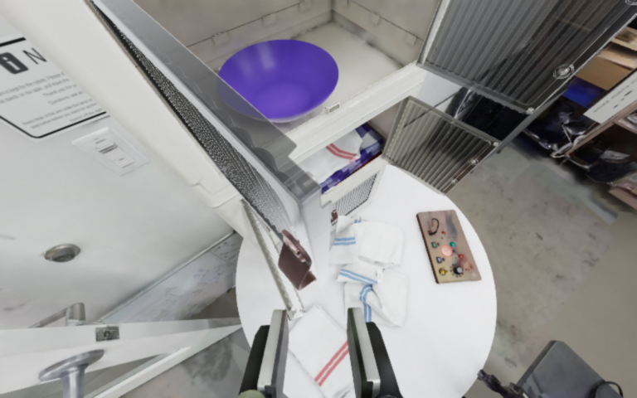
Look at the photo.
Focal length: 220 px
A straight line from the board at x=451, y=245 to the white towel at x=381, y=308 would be 37.2 centimetres long.
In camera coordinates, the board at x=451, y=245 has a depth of 79.8 centimetres.
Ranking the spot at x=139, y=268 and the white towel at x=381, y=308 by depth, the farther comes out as the spot at x=139, y=268.
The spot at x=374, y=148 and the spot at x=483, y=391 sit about 151.2 centimetres from each other.
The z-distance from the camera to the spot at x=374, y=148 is 63.4 centimetres.
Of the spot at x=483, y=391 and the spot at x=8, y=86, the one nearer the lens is the spot at x=8, y=86.
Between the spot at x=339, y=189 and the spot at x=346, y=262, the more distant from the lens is the spot at x=346, y=262.
